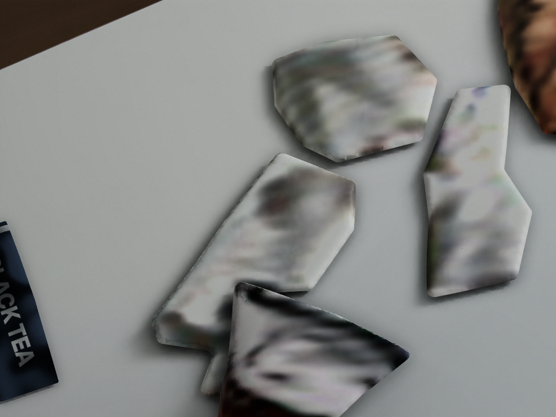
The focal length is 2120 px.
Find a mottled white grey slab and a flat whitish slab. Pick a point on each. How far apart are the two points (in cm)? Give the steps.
Mottled white grey slab: at (352, 113), depth ≈ 124.6 cm
Flat whitish slab: at (269, 217), depth ≈ 121.8 cm
Gap in the image plane ≈ 7.8 cm
Depth gap = 124.6 - 121.8 = 2.8 cm
Total distance = sqrt(gap in the image plane^2 + depth gap^2) = sqrt(7.8^2 + 2.8^2) = 8.3 cm
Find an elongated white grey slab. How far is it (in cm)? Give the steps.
Position in the image: (457, 196)
Edge pixels: (425, 192), (517, 189)
Size in the image = sqrt((517 - 425)^2 + (192 - 189)^2) = 92 px
Actual size ≈ 5.3 cm
Depth = focal length * actual size / size in the image = 2120 * 5.3 / 92 = 122.1 cm
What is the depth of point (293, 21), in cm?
129.0
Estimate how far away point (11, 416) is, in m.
1.18
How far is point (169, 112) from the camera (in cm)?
126.6
